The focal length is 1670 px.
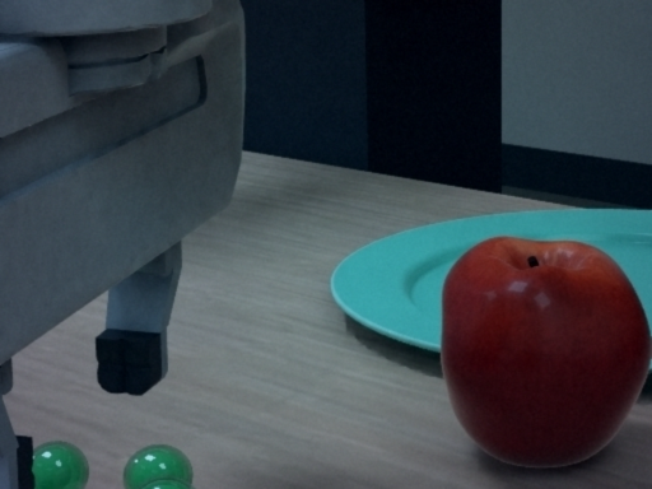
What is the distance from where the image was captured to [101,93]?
1.436 ft

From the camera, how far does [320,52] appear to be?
1.12 meters

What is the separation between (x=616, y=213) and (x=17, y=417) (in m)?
0.35

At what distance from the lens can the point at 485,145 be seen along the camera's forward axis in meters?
1.19

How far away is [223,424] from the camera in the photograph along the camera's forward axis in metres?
0.61

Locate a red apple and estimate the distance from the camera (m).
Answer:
(557, 364), 0.526 m

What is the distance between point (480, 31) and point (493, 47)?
0.063 ft

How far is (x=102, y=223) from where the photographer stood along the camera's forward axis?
1.454ft

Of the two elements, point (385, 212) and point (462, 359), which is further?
point (385, 212)

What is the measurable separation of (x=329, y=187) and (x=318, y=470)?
0.42 meters

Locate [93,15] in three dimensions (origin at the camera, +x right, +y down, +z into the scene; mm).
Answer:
(-56, -55, 403)

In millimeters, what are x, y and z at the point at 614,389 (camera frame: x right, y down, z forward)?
(92, 46, 535)

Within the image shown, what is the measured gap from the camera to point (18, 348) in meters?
0.40

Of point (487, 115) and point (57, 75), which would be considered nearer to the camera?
point (57, 75)

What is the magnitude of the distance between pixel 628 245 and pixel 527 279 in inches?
11.40

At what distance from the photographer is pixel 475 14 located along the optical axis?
45.69 inches

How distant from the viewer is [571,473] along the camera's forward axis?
0.56 m

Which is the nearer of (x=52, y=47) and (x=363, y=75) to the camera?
(x=52, y=47)
